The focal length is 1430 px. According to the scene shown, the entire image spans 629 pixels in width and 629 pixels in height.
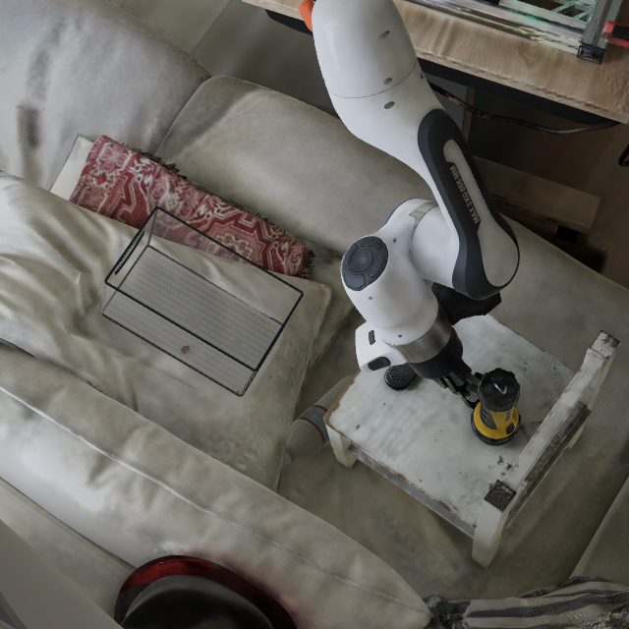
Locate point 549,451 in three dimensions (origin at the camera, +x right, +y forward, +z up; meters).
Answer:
(0.327, 1.981, -0.190)

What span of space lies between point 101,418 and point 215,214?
48.1cm

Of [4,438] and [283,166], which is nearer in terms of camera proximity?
[4,438]

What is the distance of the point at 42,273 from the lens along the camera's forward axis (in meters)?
2.113

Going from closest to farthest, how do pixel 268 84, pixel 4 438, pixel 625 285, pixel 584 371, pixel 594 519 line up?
pixel 584 371 < pixel 4 438 < pixel 594 519 < pixel 625 285 < pixel 268 84

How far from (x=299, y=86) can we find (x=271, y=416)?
98.1 centimetres

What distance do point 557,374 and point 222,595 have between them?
1.912 feet

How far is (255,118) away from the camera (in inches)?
96.31

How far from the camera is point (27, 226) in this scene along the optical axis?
2.158m

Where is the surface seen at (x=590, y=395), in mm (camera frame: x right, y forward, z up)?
(375, 1943, -110)

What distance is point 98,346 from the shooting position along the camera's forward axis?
6.834 feet

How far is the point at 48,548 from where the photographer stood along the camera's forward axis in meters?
1.929

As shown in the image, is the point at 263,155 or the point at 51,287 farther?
the point at 263,155

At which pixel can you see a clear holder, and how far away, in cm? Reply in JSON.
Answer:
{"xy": [141, 298], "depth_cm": 216.6}

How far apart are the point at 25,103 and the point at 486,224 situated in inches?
43.94

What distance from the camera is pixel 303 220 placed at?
7.858ft

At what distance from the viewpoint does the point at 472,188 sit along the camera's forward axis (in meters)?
1.683

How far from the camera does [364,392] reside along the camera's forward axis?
203.1 cm
